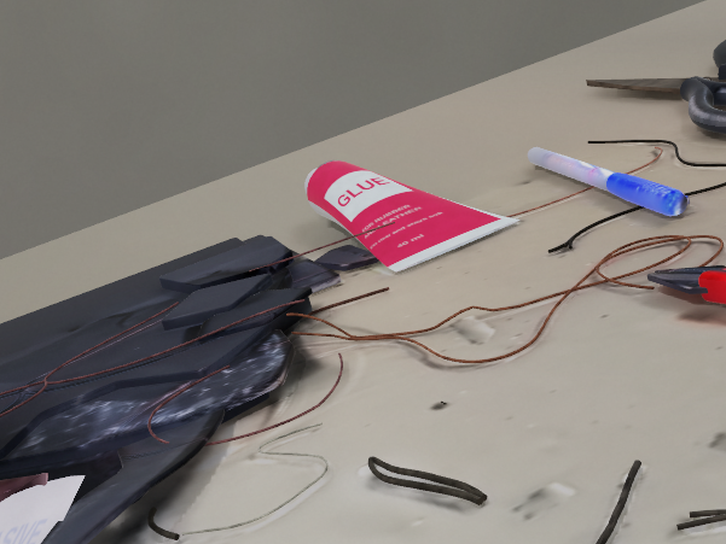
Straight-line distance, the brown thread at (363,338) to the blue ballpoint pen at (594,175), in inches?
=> 6.0
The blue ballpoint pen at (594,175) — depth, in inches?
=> 19.8
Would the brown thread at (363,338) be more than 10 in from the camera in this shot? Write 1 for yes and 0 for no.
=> 1
